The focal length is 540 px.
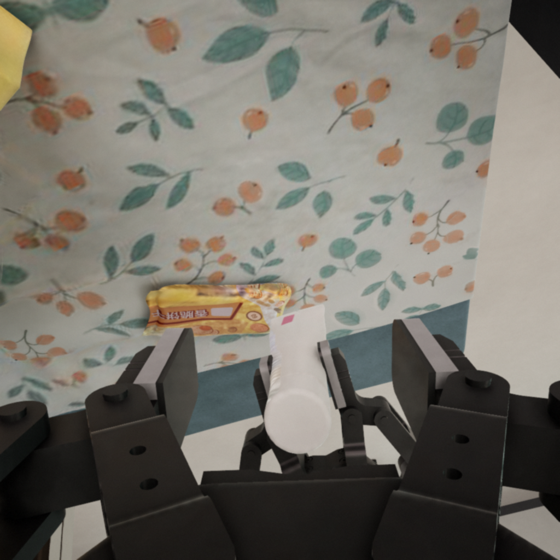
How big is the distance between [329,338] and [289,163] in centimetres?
31.7

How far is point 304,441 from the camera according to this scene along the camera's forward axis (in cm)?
25.5

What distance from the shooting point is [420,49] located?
0.416 metres

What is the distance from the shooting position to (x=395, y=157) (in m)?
0.497

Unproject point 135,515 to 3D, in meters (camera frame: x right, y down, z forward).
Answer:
(-0.018, 0.030, 0.067)

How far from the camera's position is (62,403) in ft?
2.442

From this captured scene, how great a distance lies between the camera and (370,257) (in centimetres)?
60.8

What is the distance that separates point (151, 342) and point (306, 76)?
0.386 metres

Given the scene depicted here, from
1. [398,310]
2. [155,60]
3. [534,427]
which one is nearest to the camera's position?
[534,427]

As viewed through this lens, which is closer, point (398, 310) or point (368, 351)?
point (398, 310)

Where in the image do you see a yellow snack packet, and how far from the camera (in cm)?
(177, 307), 59.1 cm

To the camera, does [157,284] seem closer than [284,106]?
No

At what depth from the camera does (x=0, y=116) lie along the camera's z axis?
0.399 meters

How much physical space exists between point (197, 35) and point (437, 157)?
250 millimetres

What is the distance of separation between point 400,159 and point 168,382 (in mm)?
425

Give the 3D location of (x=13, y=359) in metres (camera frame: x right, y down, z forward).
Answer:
(-0.318, 0.094, 0.642)

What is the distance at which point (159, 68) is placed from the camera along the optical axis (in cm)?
39.1

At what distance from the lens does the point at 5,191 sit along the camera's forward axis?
1.482ft
